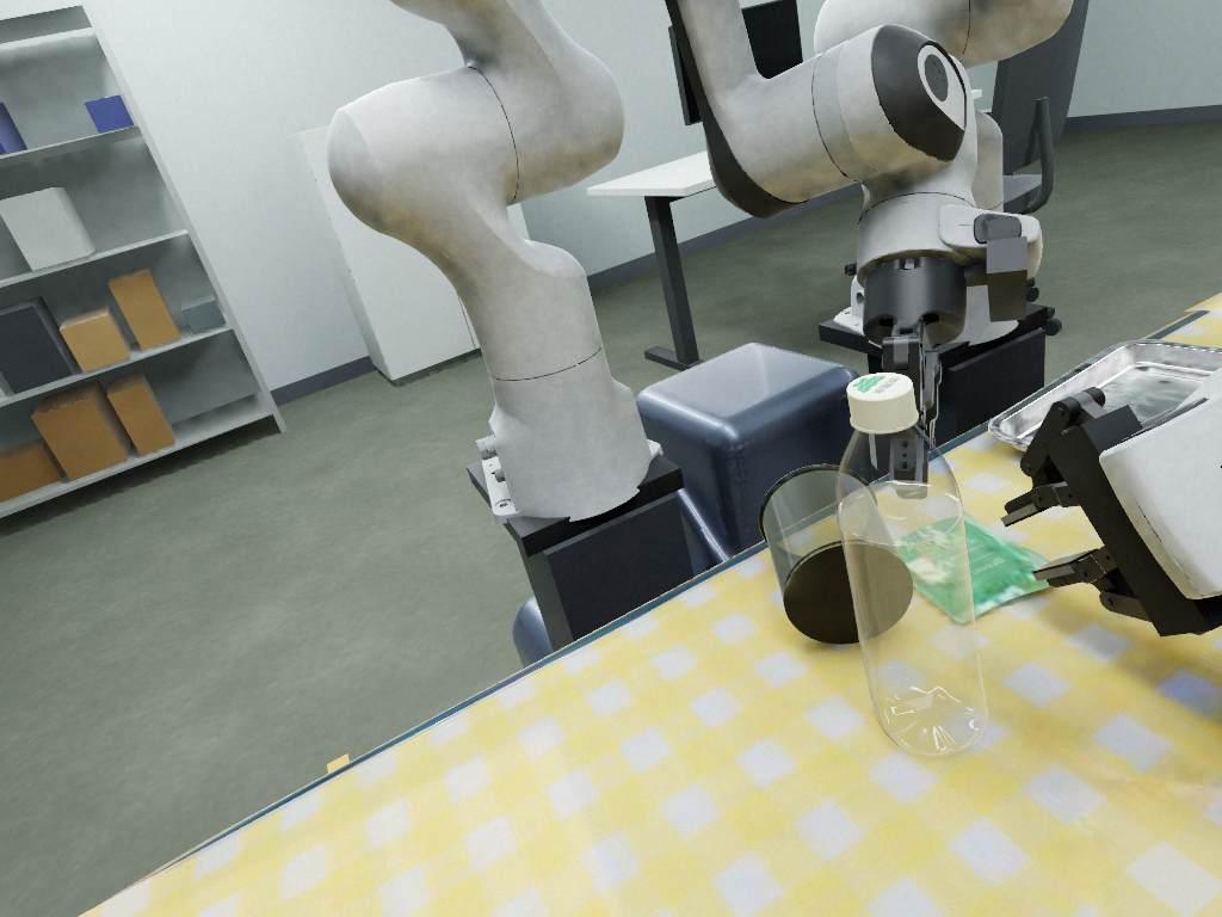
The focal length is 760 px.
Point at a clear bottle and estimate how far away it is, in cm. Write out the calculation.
Pixel: (940, 699)
Edges: (853, 598), (972, 584)
Apparent span = √((972 − 853)² + (598 − 584)²) = 120 px
Physical span ≈ 5.8 cm
Depth = focal length × physical span ÷ apparent span = 760 × 5.8 ÷ 120 = 36.7 cm
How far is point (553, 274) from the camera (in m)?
0.639
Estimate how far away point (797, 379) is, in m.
0.848
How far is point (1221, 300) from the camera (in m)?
0.847
